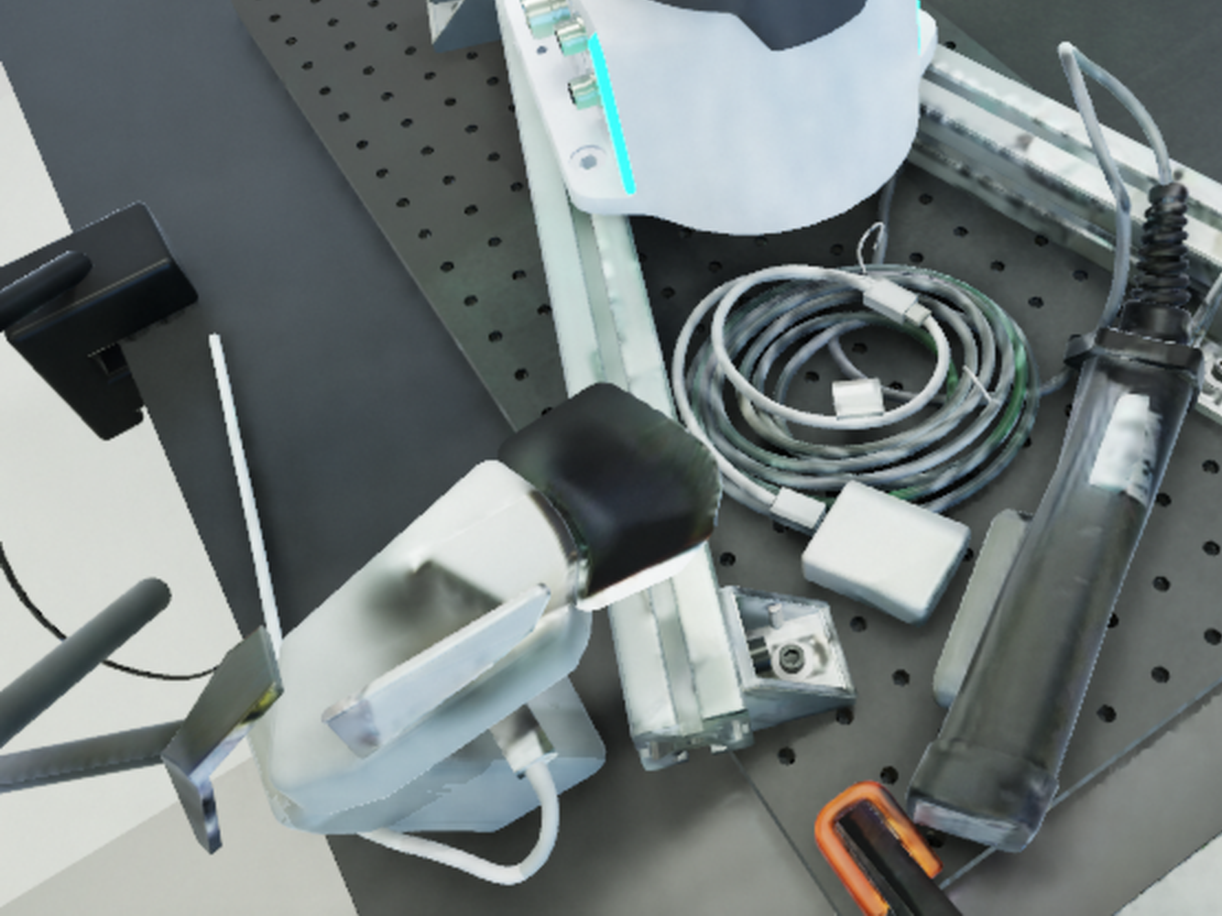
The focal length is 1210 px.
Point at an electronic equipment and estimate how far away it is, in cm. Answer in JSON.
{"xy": [516, 553], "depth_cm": 32.8}
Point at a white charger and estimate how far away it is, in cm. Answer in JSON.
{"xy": [919, 553], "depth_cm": 44.3}
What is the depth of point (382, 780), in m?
0.313
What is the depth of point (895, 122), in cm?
51.1
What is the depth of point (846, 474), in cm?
48.2
